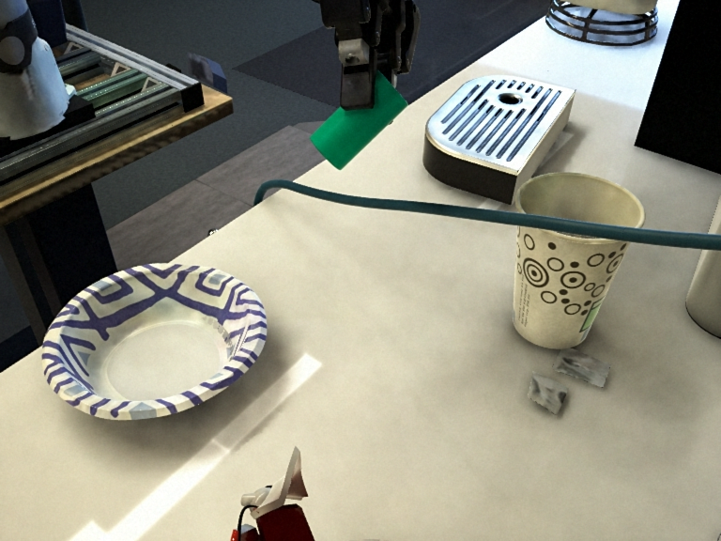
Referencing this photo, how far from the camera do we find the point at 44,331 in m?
1.26

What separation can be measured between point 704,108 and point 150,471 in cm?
62.9

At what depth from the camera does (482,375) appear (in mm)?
507

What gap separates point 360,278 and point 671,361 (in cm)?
25.5

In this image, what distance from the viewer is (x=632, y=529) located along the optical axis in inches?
16.35

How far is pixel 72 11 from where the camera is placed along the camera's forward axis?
1.28 meters

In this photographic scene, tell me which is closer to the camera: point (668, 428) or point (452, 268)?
point (668, 428)

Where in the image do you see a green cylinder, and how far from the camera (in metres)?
(362, 125), 0.426 metres

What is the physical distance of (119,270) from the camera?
1.91m

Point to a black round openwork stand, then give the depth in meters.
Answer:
[645, 18], 0.978 meters

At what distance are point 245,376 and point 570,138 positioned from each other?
0.48 meters

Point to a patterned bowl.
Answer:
[182, 315]

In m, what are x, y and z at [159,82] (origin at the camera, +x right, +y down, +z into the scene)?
(-0.314, -0.294, 1.060)

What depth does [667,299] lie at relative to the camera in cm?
57.4

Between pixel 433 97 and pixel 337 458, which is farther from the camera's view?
pixel 433 97

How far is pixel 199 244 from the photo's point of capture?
62.1 cm

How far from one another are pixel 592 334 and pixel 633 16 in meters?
0.74

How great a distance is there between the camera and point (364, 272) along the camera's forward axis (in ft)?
1.95

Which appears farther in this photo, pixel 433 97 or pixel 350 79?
pixel 433 97

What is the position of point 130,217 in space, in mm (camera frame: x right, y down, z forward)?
(-713, -164, 2101)

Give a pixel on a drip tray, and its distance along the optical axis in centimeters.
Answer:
(510,139), 69.3 centimeters
